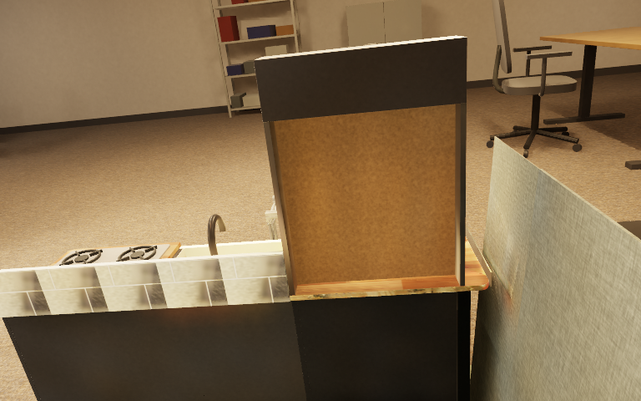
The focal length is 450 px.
the surface at [272, 71] z distance from camera (mm): 746
the surface at [629, 309] distance from lens (mm): 503
the surface at [476, 292] camera depth (mm): 1745
